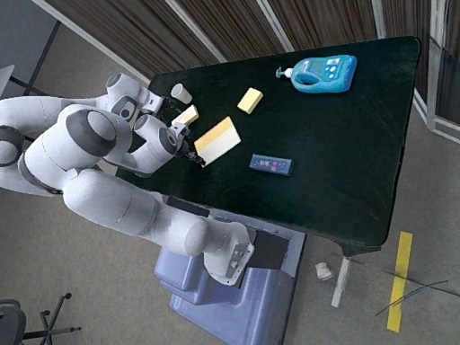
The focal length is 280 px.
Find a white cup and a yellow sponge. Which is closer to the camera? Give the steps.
White cup: pixel (175, 92), depth ≈ 143.2 cm
Yellow sponge: pixel (247, 102), depth ≈ 119.0 cm
Depths: 119.0 < 143.2
Closer to the camera: yellow sponge
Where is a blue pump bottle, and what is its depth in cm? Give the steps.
Location: (324, 77)
Edge pixels: (291, 73), (353, 73)
Size in the image = 353 - 291 = 62 px
Physical size ≈ 22.6 cm
Depth = focal length · physical size / size in the image = 280 · 22.6 / 62 = 102.1 cm
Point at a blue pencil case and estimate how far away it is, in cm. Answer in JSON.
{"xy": [281, 166], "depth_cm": 100.0}
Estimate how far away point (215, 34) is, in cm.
185.2
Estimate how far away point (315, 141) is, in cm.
98.9
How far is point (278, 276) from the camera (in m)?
1.28
